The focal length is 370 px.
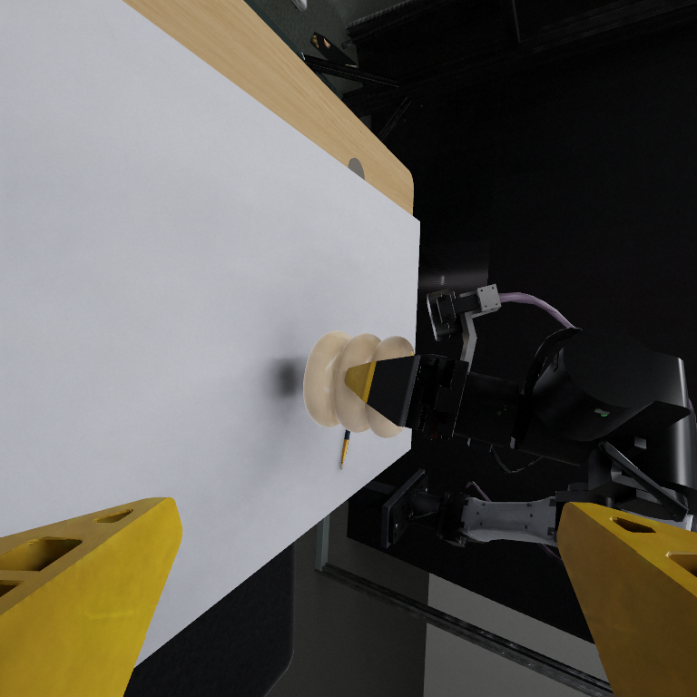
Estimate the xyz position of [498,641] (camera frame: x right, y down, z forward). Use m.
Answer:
(0.536, 1.045, 1.309)

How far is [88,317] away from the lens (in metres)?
0.249

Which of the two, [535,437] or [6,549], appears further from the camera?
[535,437]

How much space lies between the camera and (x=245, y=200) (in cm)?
36.2

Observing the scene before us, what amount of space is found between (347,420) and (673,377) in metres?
0.241

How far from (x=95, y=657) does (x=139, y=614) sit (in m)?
0.012

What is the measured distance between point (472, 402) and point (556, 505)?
1.096 feet

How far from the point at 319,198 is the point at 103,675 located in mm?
472

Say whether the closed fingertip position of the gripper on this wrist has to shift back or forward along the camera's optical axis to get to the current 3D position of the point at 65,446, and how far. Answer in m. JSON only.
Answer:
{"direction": "forward", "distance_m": 0.153}

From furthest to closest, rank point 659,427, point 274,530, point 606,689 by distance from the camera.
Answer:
point 606,689
point 274,530
point 659,427

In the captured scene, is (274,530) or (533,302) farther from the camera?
(274,530)

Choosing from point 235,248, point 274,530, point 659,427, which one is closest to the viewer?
point 659,427

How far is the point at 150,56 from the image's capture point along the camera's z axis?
274 mm

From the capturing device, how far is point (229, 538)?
14.62 inches

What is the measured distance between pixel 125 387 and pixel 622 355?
0.341 metres

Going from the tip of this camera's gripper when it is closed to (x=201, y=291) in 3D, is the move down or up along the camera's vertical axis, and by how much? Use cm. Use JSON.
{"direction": "up", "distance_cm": 9.1}

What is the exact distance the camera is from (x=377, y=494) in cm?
78.3

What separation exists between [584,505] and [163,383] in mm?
299

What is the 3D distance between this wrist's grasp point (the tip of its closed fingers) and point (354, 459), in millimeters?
524

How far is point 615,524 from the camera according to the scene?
7.2cm

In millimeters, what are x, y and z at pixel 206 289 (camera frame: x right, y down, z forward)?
(-128, -53, 329)

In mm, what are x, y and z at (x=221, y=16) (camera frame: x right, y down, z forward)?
(-120, -315, 348)

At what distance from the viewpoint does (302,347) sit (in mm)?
457

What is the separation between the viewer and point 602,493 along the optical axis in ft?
0.945

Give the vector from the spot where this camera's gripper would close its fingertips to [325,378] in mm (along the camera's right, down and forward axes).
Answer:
(-25, -12, 258)

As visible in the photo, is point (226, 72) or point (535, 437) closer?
point (535, 437)

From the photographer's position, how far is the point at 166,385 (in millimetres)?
302
